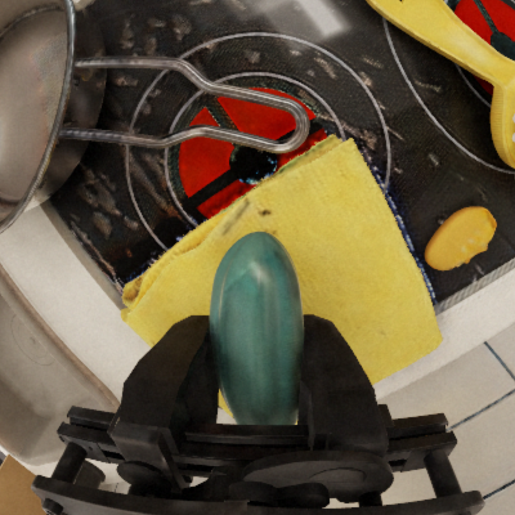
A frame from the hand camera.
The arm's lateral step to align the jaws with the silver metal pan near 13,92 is 10.2 cm left.
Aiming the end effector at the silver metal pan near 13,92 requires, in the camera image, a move up.
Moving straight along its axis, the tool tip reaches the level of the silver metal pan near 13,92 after 1.6 cm.
